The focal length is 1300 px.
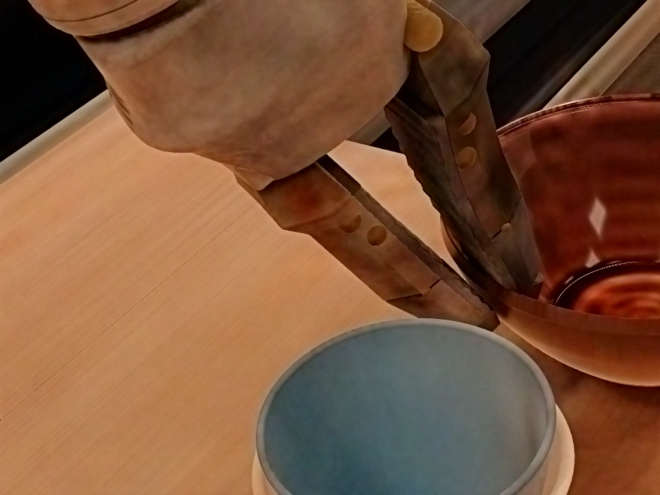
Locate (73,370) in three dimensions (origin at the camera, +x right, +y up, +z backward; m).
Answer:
(-0.111, -0.053, -0.563)

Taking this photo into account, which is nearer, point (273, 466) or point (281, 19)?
point (281, 19)

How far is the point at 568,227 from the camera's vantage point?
1.723ft

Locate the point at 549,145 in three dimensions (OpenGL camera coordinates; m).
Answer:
(0.088, 0.041, -0.524)

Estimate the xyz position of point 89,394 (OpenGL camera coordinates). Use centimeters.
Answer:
(-10.1, -6.2, -54.8)

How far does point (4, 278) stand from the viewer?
62.8 centimetres

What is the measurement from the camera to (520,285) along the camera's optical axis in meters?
0.429

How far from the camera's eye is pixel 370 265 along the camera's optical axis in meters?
0.405

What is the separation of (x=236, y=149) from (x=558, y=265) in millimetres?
203

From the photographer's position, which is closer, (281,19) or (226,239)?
(281,19)

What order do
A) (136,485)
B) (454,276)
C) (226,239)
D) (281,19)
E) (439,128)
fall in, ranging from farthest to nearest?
(226,239)
(136,485)
(454,276)
(439,128)
(281,19)

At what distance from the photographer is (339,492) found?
39.9 centimetres

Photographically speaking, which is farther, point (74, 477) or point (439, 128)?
point (74, 477)

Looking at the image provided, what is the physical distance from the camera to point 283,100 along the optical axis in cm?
34.4

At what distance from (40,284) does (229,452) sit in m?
0.163

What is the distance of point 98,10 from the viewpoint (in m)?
0.316

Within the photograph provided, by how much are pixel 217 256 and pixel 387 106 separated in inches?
8.55

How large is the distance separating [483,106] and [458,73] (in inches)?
0.70

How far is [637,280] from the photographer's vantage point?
51.4 cm

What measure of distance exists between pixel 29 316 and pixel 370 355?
0.259 metres

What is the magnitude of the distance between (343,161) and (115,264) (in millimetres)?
129

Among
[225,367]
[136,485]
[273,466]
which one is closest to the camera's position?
[273,466]

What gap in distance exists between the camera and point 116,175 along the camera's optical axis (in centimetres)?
69.1
